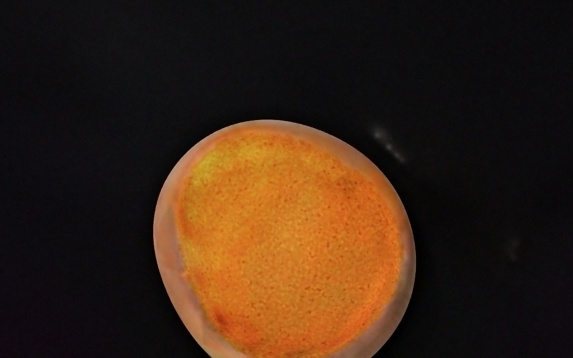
Query: Work out how far the round dish seen at (248, 250) is from pixel (397, 161).
Result: About 2.8 in.
Query: Can you tell how far pixel (555, 303) is from the camera?
Result: About 15.3 in.
Query: Find the distance between the round dish seen at (248, 250) and the camera.
Result: About 15.1 in.
Query: Pixel (451, 165) and pixel (555, 303): distance?
Result: About 2.7 in.
Query: Is the gap between the camera and pixel (451, 165) smaller than 30 in? Return a boolean.
Result: True
Query: How much distance separates the camera from pixel (548, 224)?
Result: About 15.6 in.
Query: Depth reading at pixel (459, 151)?
Result: About 15.8 in.
Query: Camera-to-pixel (397, 161) range?
Result: About 15.7 in.
